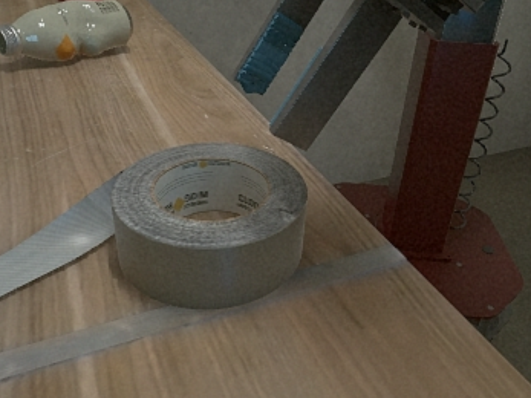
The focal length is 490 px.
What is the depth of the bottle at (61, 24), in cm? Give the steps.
Physical span ≈ 7.5 cm
Edges: (58, 3), (67, 59)
Span in the image = √((67 - 58)² + (59 - 3)²) = 57 px
Distance = focal length · physical span / span in the image = 490 · 7.5 / 57 = 64.5 cm
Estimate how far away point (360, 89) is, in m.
1.895
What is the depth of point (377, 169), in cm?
213.2
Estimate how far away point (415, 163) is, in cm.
109.1
